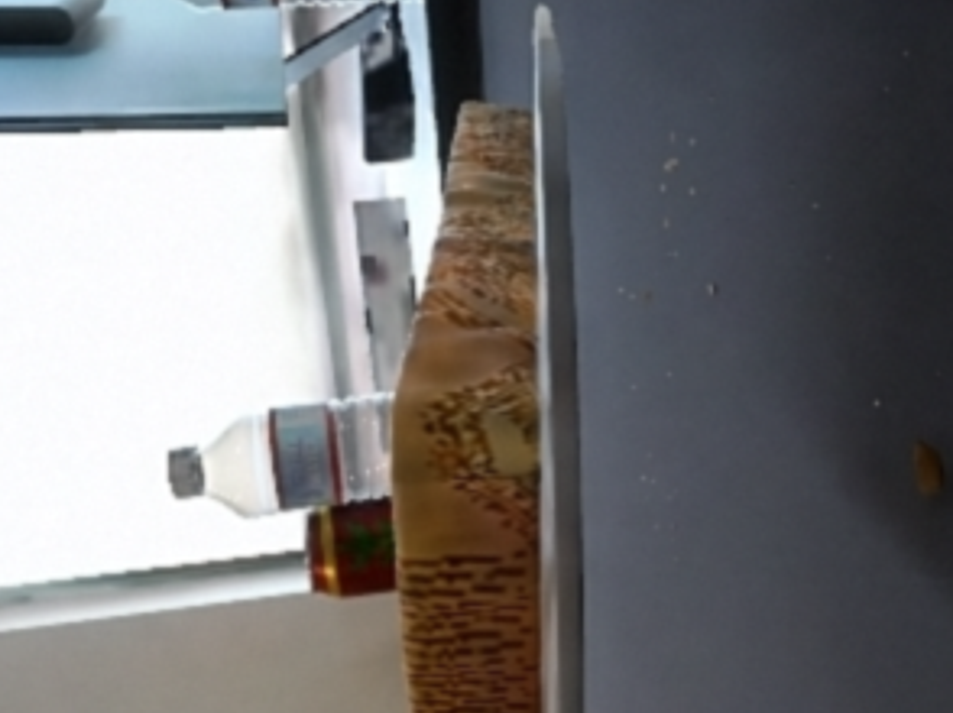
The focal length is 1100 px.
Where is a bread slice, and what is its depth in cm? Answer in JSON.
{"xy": [494, 610], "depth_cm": 8.1}
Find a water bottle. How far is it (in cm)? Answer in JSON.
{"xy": [267, 481], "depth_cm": 63.4}
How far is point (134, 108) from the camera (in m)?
0.573
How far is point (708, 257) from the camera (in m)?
0.242
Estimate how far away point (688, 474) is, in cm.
27.5
